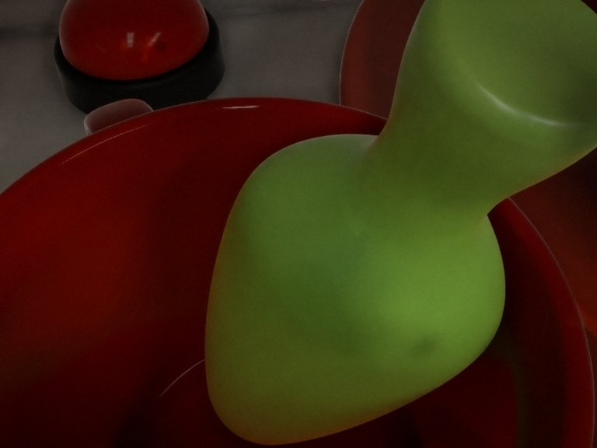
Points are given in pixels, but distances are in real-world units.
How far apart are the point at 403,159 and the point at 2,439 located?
0.075 metres

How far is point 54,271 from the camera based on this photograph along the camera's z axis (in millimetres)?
106

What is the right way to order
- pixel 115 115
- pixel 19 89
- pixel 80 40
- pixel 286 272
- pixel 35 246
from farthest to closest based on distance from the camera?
1. pixel 19 89
2. pixel 80 40
3. pixel 115 115
4. pixel 35 246
5. pixel 286 272

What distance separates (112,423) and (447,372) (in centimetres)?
9.3

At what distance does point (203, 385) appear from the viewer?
0.525 ft

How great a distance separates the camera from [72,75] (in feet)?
0.722

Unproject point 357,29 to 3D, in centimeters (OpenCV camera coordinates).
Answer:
(1.8, -5.9, 18.6)

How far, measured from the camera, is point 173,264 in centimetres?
13.2

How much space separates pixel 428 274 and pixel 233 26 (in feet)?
0.730

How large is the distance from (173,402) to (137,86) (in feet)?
0.375

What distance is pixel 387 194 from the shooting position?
6.8 centimetres

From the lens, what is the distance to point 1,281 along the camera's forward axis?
3.72 inches

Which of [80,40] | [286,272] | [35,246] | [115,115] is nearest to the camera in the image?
[286,272]

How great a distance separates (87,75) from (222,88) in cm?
5.2

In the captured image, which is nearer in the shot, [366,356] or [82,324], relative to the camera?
[366,356]

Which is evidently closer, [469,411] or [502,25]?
[502,25]

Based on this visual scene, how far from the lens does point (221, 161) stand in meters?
0.115

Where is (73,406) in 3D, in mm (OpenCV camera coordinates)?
(-46, 37, 124)

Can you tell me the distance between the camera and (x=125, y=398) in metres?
0.148

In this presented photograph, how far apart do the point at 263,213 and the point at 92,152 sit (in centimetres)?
3.9

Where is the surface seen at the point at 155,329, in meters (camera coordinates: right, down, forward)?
(-0.034, 0.025, 0.144)

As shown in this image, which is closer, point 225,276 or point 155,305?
point 225,276

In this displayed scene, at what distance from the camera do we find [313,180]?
0.078 m
